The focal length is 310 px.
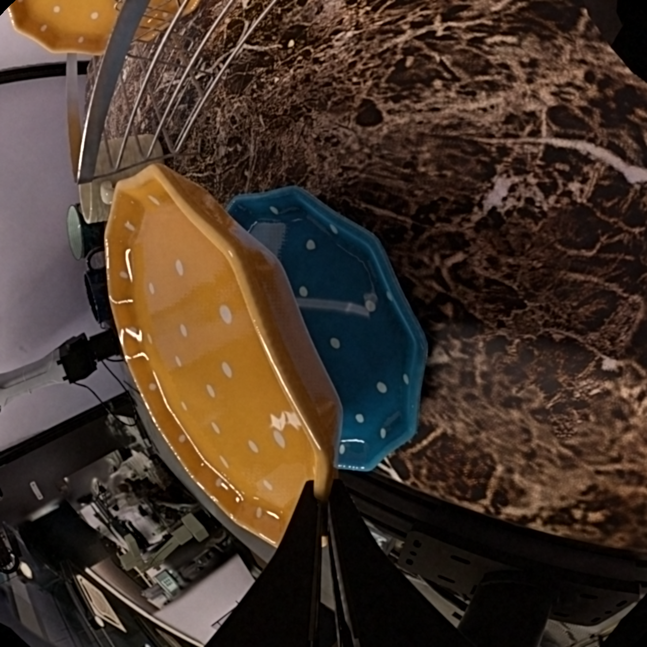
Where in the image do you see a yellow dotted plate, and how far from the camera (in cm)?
(262, 363), 9.8 cm

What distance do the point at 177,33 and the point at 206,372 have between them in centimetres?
35.9

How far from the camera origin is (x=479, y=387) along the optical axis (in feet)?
0.484

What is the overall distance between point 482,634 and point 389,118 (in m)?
0.294

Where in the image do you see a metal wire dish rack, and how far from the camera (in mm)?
(83, 173), 146 mm

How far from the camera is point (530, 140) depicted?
0.306 feet

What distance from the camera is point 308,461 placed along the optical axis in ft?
0.324

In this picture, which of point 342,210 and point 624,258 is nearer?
point 624,258

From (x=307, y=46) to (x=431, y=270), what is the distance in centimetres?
15.8

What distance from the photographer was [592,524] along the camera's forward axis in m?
0.113

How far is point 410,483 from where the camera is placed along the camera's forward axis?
0.661ft

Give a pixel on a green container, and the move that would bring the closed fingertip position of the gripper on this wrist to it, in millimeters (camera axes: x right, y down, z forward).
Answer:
(74,215), offset (-506, -275, 360)

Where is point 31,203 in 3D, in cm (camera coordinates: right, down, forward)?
(-76.2, -31.2, 50.1)

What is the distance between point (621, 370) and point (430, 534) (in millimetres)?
157

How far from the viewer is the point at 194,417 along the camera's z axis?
6.74 inches

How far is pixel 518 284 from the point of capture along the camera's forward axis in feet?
0.392

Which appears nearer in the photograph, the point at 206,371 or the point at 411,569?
the point at 206,371

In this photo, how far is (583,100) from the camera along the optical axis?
0.070m

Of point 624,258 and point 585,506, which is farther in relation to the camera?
point 585,506

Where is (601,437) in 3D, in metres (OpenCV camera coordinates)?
(0.145, 0.060, 0.106)
